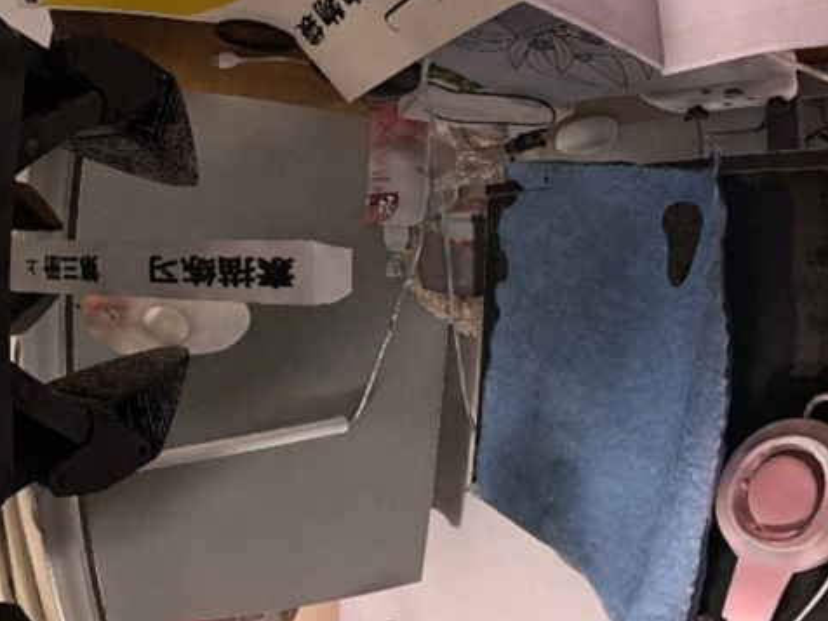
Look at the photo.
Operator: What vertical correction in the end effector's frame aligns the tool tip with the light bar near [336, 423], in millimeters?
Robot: The up/down offset of the light bar near [336, 423] from the tool axis, in the gripper's frame, is 181 mm down.
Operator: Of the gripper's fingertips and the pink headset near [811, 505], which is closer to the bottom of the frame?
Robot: The pink headset near [811, 505] is nearer the bottom of the frame than the gripper's fingertips.
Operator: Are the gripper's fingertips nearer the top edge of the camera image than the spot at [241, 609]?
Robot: Yes.
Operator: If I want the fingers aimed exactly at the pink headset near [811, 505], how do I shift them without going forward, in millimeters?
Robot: Relative to where the gripper currently aims, the pink headset near [811, 505] lies 302 mm to the right and 118 mm down.
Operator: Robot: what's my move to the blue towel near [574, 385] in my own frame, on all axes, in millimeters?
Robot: Seen from the gripper's frame, the fingertips reach the blue towel near [574, 385] by moving 219 mm to the right, 93 mm down and 216 mm forward.
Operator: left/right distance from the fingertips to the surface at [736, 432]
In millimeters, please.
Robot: In the left-right direction, the surface at [736, 432] is displaced from the claw by 308 mm to the right.
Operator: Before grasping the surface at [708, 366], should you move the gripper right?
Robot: Yes.
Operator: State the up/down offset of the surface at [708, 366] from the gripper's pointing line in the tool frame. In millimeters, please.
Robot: The tool-frame vertical offset from the gripper line to the surface at [708, 366] comes out to 53 mm down.
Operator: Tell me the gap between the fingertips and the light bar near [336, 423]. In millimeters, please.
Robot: The gap from the gripper tips to the light bar near [336, 423] is around 437 mm.
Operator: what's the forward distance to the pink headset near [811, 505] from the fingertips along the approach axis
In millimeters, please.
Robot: The along-axis distance from the fingertips to the pink headset near [811, 505] works out to 10 mm.
